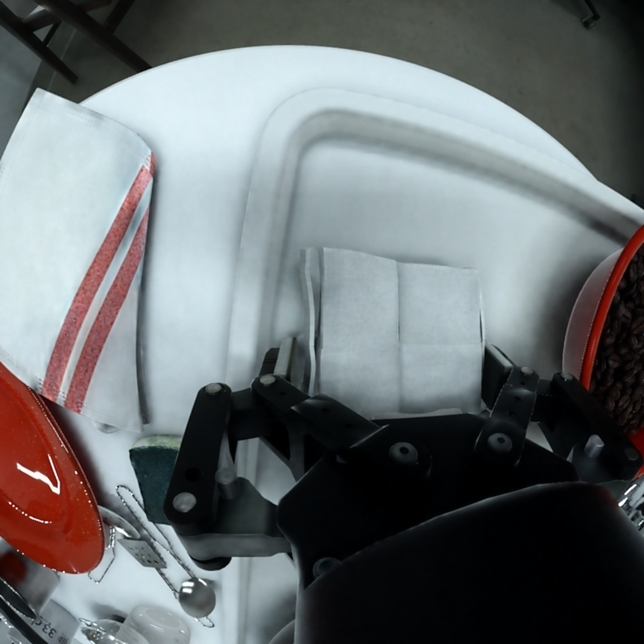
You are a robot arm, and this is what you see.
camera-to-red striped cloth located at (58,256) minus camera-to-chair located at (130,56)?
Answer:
Close to -454 mm.
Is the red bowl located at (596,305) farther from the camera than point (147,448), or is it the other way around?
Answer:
Looks like point (147,448).
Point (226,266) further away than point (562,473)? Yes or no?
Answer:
Yes
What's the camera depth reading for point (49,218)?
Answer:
That's 118 mm.
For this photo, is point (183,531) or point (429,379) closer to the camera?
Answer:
Closer: point (183,531)
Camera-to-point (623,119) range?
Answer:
781 mm or so.
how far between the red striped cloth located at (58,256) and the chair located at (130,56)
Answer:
roughly 899 mm
